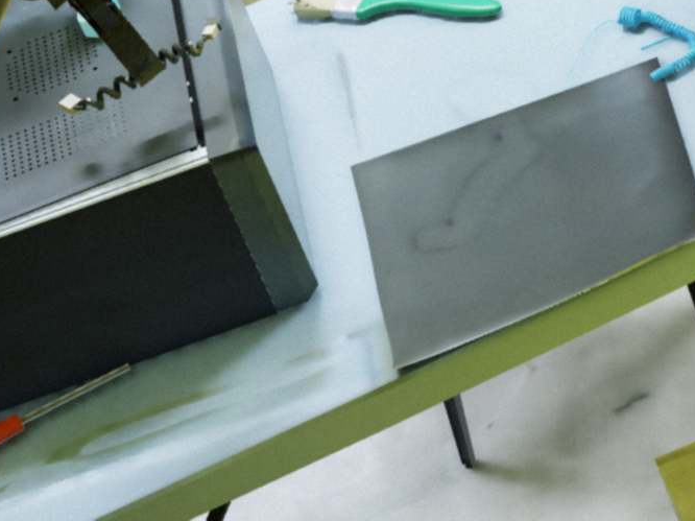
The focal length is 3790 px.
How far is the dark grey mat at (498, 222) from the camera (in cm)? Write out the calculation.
Physical size ≈ 27.4 cm
Endpoints: (372, 267), (688, 155)
Size in the image = sqrt((688 - 372)^2 + (267 - 155)^2) = 335 px
Distance from the camera = focal length * physical size / size in the image = 3790 * 27.4 / 335 = 310.0 cm
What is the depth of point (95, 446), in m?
3.073
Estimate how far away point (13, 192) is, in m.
3.078
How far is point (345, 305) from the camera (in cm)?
309.7
